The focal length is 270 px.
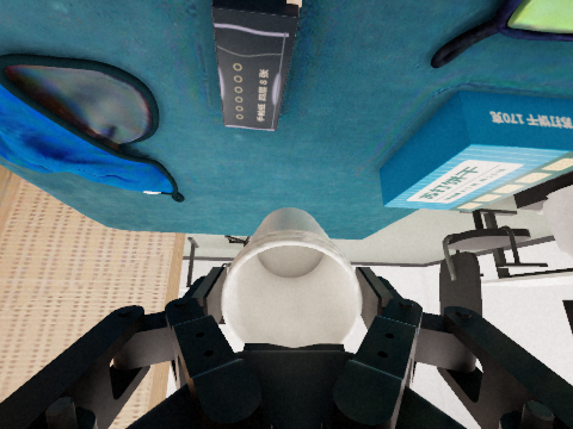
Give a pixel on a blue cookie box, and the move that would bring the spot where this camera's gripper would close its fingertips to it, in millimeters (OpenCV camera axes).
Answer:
(469,132), offset (155, -108, 85)

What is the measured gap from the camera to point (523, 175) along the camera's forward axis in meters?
0.288

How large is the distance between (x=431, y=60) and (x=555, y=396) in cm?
23.0

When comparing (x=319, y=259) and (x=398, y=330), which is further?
(x=319, y=259)

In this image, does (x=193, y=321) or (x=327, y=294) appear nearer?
(x=193, y=321)

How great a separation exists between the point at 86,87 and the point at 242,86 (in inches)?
5.80

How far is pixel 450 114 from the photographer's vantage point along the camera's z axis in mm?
259

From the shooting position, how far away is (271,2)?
0.532 feet

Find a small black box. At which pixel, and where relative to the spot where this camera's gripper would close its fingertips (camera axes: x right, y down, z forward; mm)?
(265, 33), offset (-16, -152, 20)

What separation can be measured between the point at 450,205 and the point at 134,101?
15.63 inches

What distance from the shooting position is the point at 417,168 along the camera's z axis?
0.306 metres

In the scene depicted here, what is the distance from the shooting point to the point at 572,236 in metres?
0.409

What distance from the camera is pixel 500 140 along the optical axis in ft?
0.779

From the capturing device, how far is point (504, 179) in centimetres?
29.6

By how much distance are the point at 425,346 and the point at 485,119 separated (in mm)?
231

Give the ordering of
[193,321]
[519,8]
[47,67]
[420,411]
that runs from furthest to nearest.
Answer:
[47,67]
[519,8]
[193,321]
[420,411]

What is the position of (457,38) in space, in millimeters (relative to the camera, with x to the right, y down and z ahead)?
(123, -126, 198)

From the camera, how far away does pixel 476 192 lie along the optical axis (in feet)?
1.083

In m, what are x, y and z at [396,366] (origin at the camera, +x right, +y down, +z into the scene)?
(0.027, 0.037, 0.067)
